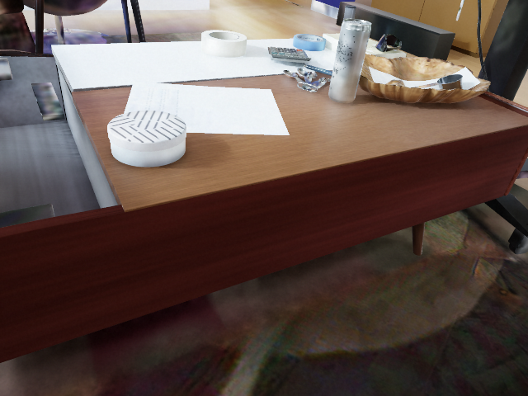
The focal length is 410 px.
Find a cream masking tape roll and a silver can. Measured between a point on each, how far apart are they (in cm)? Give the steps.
Cream masking tape roll: at (223, 46), depth ≈ 101.2 cm
Silver can: at (346, 63), depth ≈ 80.0 cm
Difference across the image ≈ 28.4 cm
Depth difference = 101.2 - 80.0 = 21.2 cm
Straight-line distance = √(difference across the image² + depth difference²) = √(28.4² + 21.2²) = 35.4 cm
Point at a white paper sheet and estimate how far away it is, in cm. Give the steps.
Position in the image: (243, 110)
Edges: (126, 104), (280, 114)
Span in pixels = √((280 - 126)² + (114 - 104)²) = 154 px
True span ≈ 27.9 cm
Distance from the camera = focal length · true span / span in pixels = 410 · 27.9 / 154 = 74.3 cm
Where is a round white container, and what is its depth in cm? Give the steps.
Position in the image: (127, 157)
Edges: (112, 154), (184, 152)
Span in pixels = √((184 - 112)² + (154 - 152)²) = 72 px
True span ≈ 10.0 cm
Distance from the camera = focal length · true span / span in pixels = 410 · 10.0 / 72 = 56.9 cm
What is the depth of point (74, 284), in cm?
50.7
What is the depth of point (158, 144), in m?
0.55
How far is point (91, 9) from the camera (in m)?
2.11
